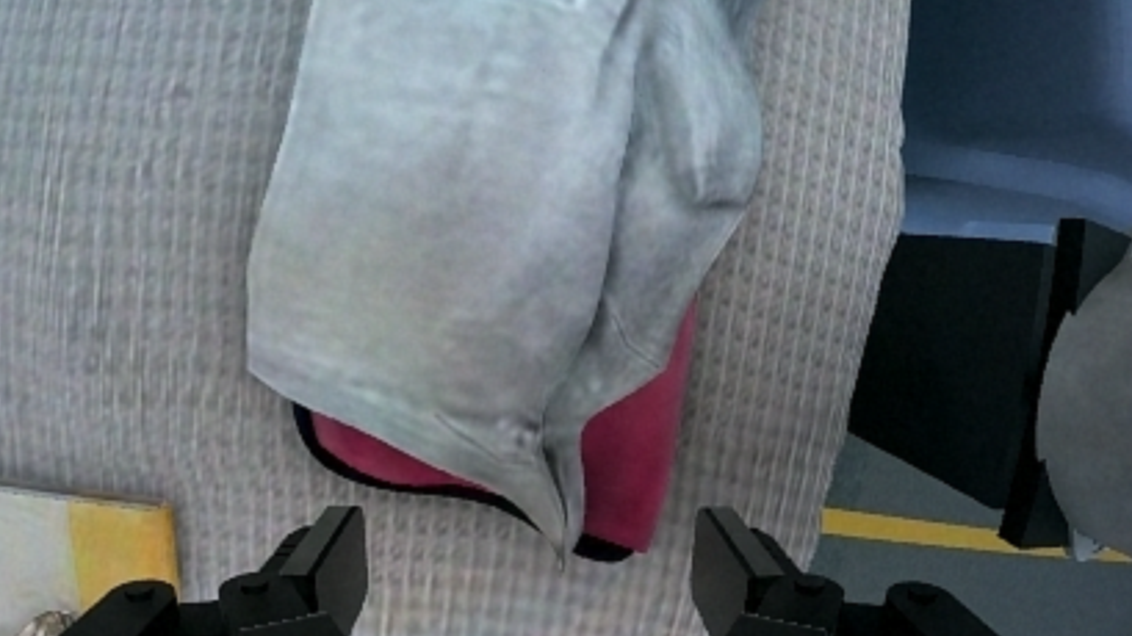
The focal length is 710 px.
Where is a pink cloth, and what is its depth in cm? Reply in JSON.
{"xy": [640, 418], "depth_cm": 24.4}
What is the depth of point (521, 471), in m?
0.21
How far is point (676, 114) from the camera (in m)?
0.19
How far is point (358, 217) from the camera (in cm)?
19.6
